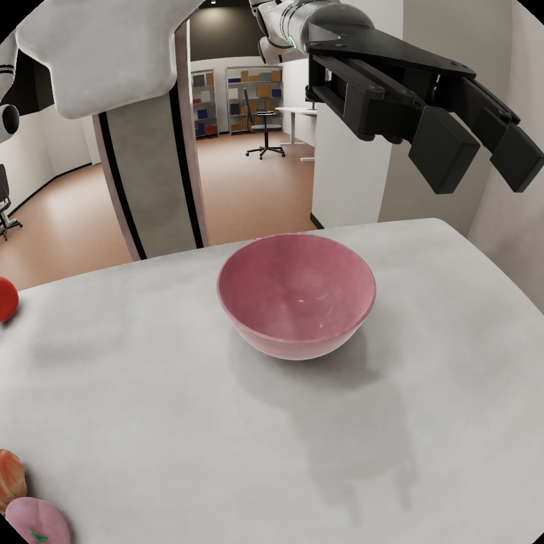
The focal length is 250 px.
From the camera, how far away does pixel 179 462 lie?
0.162 metres

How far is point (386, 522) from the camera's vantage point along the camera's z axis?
0.367ft

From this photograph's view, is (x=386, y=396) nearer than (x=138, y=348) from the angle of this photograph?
Yes

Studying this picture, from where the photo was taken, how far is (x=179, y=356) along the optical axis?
24.8 centimetres

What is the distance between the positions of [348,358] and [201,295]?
0.196m

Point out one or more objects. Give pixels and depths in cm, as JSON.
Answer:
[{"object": "red round toy", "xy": [0, 292], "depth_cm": 25.3}, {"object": "pink bowl", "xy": [315, 303], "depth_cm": 29.1}]

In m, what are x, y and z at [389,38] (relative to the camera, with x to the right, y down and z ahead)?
(0.062, -0.128, 0.084)

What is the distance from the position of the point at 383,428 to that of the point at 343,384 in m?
0.059

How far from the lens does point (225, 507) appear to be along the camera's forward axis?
0.134 m

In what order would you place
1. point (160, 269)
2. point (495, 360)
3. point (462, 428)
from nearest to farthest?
point (462, 428), point (495, 360), point (160, 269)

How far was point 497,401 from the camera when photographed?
171mm

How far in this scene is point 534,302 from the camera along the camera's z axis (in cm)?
88.2

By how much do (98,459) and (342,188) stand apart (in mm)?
1514

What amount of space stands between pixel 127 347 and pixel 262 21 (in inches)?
16.63

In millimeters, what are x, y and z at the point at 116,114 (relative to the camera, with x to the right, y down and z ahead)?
(-337, -342, 397)

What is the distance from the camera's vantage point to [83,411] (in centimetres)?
18.6

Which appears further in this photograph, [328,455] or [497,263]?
[497,263]

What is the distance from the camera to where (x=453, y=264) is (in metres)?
0.355
